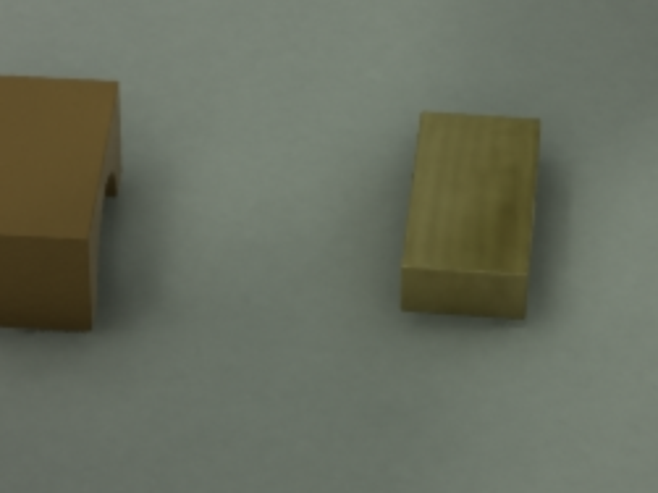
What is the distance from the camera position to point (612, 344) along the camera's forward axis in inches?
31.39

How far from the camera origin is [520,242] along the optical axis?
2.633 ft

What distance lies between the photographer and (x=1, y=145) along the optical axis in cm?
80.7

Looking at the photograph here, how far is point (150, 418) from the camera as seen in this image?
777 mm

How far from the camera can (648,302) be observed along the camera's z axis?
0.809 m

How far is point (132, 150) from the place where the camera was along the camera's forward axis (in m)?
0.851

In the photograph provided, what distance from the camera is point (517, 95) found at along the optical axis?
0.870 meters

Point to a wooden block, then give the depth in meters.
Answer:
[449,203], 0.813 meters
